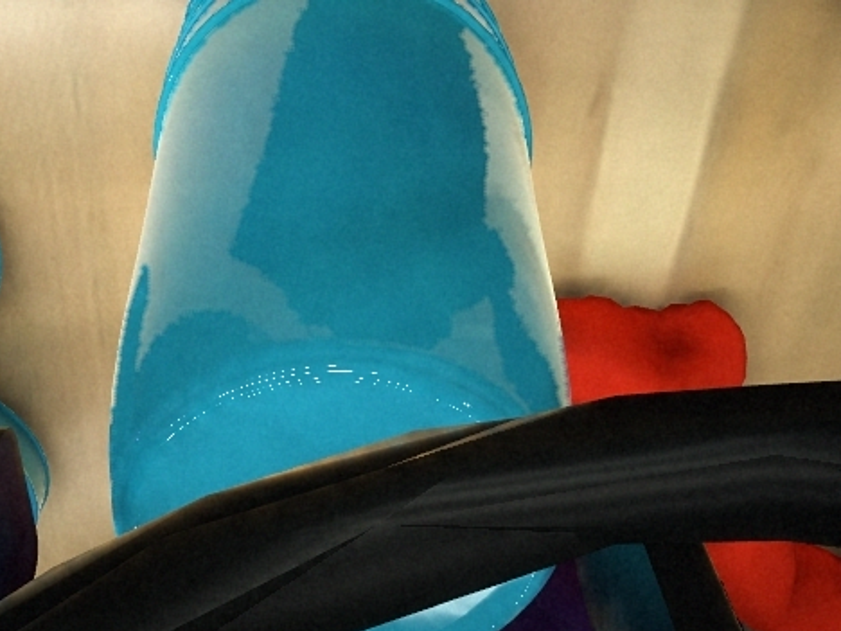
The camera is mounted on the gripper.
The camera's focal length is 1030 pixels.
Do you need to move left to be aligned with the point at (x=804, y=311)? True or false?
false
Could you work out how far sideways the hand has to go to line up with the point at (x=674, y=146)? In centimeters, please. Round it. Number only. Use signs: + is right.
9
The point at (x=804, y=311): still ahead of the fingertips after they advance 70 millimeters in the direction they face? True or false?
true
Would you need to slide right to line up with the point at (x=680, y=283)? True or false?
true
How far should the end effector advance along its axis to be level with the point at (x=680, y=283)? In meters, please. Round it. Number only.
0.15
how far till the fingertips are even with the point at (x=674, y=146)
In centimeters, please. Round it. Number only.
15
